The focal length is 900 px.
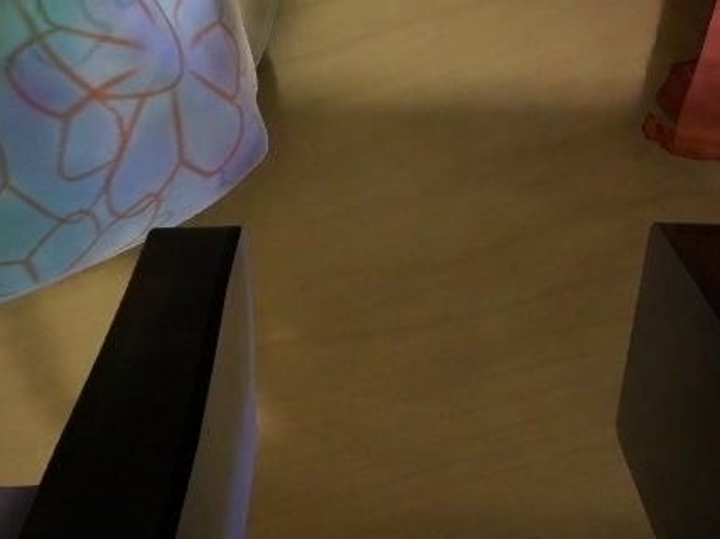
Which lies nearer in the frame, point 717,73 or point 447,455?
point 717,73

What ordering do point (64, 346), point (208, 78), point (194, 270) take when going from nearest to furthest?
point (194, 270) → point (208, 78) → point (64, 346)

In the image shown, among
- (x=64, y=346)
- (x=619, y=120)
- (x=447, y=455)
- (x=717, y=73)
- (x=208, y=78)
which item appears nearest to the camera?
(x=208, y=78)

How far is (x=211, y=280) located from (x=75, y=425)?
16 millimetres

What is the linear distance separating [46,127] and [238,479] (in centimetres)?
8.1

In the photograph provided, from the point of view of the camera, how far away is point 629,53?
0.210 meters

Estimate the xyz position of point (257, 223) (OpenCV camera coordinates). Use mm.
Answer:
(-26, -12, 230)

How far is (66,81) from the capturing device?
129 mm

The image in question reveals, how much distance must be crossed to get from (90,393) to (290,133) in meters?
0.173

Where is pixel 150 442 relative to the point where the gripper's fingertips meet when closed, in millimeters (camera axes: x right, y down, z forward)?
(-18, 4, -29)

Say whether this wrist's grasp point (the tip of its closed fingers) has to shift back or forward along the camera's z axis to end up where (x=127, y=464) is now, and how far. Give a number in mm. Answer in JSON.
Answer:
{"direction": "back", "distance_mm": 30}

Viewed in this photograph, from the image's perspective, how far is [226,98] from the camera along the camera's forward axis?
5.98 inches

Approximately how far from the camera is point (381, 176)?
0.735 feet

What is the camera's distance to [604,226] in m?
0.232

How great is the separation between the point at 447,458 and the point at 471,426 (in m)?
0.014

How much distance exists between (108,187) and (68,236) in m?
0.010

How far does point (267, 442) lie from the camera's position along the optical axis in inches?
10.46

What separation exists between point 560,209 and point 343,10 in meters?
0.075

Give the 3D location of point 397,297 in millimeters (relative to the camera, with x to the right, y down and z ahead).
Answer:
(10, 7, 242)

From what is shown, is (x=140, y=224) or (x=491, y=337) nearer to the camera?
(x=140, y=224)

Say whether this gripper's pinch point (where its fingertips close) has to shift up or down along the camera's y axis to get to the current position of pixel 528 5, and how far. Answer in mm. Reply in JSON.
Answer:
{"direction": "up", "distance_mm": 64}

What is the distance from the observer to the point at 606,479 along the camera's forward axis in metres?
0.275

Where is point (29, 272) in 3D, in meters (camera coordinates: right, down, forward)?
(-0.053, 0.000, 0.143)

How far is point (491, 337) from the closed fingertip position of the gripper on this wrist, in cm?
17.6

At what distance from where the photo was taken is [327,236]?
0.762 ft

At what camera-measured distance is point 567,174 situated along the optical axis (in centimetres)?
22.5
